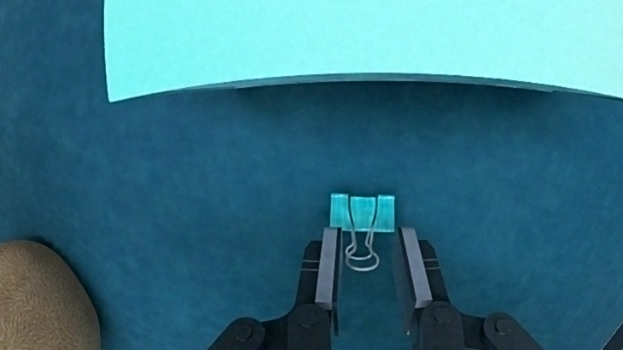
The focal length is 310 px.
[request] Work out how far left or right pixel x=346, y=99 is from the claw. In inches, please. Answer in JSON. Count right as positive.
[reply] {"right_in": -0.4}
[request] Can you confirm pixel x=237, y=139 lies to the right of the end effector? Answer in JSON.
[reply] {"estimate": false}
[request] What is the depth gap between the gripper fingertips and the teal binder clip, along the approach direction only in inches? Answer in JSON.
[reply] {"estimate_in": 1.3}
[request] Give me the range from the camera to pixel x=370, y=153. In inches, please. Answer in JSON.
[reply] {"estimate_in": 5.9}
[request] how much further forward from fingertips to pixel x=237, y=139
In inches, please. Answer in JSON.
[reply] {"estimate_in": 2.0}
[request] Determine the axial distance between the fingertips and pixel x=346, y=99. In inches, please. Answer in JSON.
[reply] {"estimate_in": 2.2}
